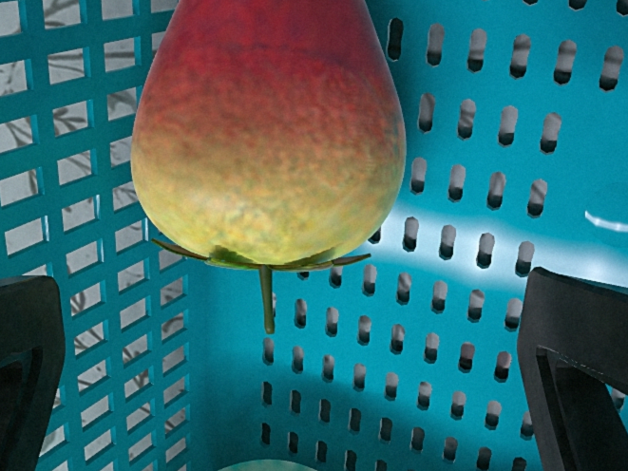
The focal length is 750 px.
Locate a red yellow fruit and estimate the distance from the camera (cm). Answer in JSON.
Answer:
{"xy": [271, 25], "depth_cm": 13.4}

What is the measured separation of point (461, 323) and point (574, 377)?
0.271 ft

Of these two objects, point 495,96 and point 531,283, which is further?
point 495,96

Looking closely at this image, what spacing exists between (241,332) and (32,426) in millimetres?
112

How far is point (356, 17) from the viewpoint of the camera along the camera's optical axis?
0.144 m

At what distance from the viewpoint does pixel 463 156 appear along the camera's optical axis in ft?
0.555

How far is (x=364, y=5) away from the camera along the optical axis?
148 mm

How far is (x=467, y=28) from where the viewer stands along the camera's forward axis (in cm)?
15.7

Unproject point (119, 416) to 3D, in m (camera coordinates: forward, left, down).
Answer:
(0.190, 0.049, 0.045)

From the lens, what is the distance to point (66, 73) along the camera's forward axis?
8.03 inches

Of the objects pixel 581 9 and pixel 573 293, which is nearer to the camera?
pixel 573 293

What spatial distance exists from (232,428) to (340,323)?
0.185ft

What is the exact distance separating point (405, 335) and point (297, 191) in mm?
73

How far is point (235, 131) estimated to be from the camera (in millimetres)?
132

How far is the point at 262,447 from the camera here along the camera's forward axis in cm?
22.9

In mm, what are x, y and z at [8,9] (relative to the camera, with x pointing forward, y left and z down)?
(202, 83, -61)

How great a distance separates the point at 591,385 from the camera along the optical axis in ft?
0.339

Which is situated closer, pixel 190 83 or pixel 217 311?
pixel 190 83
